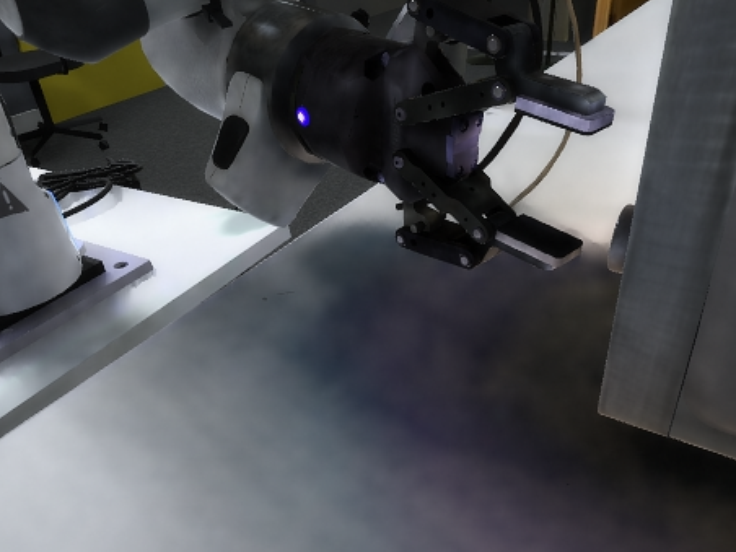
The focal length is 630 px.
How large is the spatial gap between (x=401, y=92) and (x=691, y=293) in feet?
0.568

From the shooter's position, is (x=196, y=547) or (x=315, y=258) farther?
(x=315, y=258)

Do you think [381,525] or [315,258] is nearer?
[381,525]

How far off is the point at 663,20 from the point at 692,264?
1033 mm

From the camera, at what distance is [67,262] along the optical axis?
702 millimetres

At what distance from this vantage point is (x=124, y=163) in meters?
1.060

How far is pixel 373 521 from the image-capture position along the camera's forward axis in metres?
0.258

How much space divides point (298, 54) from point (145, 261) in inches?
18.97

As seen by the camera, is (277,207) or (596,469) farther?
(277,207)

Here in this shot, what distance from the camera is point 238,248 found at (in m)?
0.811

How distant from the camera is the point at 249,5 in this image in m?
0.385

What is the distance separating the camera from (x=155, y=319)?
2.272 ft

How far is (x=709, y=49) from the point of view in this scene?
7.41 inches

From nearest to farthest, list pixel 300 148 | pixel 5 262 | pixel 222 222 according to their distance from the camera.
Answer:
1. pixel 300 148
2. pixel 5 262
3. pixel 222 222

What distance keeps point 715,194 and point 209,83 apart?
12.21 inches

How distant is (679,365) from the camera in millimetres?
239

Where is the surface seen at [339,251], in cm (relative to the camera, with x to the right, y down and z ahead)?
(-2.1, -1.7, 46.5)

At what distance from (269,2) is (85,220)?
25.17 inches

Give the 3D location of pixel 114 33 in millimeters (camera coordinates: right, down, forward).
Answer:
(-134, -127, 343)

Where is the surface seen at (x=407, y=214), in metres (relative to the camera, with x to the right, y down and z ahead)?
(0.023, -0.035, 0.365)

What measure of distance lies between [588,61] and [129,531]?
84.7 centimetres

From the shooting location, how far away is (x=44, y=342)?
65.2 cm

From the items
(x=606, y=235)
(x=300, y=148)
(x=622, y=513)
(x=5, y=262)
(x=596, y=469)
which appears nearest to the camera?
(x=622, y=513)
